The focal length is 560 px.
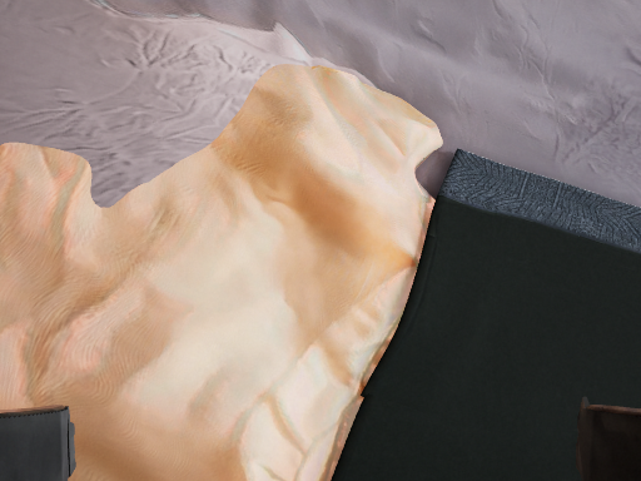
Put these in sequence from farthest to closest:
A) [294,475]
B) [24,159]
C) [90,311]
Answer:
1. [24,159]
2. [90,311]
3. [294,475]

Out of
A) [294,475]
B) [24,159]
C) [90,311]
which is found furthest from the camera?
[24,159]

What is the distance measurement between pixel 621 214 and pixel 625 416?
34.4 cm

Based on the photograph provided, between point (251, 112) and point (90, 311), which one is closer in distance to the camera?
point (90, 311)

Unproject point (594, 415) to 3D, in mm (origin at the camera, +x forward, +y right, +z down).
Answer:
(97, 48, 30)

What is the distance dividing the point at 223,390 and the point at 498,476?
171 mm

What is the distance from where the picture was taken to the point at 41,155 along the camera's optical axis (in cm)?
38.9

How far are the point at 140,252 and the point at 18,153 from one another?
0.385 ft

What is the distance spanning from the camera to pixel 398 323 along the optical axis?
36.0 centimetres

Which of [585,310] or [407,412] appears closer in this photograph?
[407,412]

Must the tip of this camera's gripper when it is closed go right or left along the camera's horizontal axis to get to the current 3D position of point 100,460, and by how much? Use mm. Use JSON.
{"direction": "left", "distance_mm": 130}

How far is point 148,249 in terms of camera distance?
14.45 inches

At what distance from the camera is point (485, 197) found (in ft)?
1.287

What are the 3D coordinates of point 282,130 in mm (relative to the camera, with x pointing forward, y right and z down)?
(399, -27, -78)

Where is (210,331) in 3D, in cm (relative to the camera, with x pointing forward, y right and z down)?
(35.3, -6.9, 5.7)

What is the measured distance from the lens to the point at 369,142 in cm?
40.4

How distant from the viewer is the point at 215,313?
357mm

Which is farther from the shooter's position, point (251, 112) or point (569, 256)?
point (251, 112)

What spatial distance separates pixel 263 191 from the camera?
38.6cm

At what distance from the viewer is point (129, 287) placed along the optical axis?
35.9 centimetres

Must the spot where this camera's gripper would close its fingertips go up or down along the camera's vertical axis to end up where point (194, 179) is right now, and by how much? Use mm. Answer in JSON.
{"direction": "up", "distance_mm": 79}

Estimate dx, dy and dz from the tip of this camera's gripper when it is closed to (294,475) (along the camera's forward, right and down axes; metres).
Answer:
(0.224, -0.016, 0.101)

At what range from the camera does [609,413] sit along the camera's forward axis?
9.2cm

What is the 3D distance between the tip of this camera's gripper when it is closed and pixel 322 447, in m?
0.248

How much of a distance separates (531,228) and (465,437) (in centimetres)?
14.8

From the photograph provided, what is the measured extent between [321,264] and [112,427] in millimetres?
162
